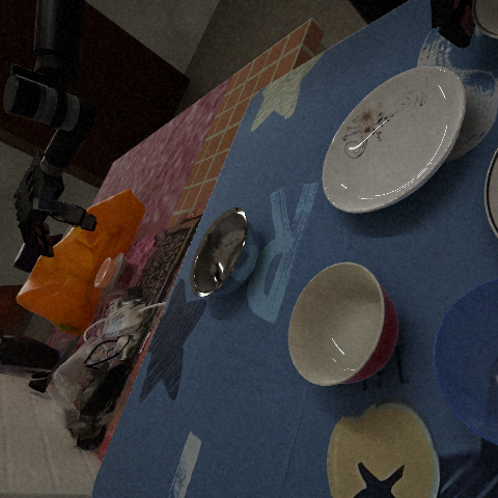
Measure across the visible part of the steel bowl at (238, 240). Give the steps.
Physical span ≈ 12.5 cm
Opposite edges: (206, 296), (246, 215)
Span in the image = √((246 − 206)² + (296 − 215)²) = 90 px
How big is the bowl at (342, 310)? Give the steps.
Physical span ≈ 10.3 cm
Opposite edges: (343, 262), (343, 383)
Span in the image = 383 − 262 = 121 px
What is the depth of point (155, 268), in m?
1.087
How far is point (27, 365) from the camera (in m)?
1.300
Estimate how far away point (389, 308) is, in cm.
29.5
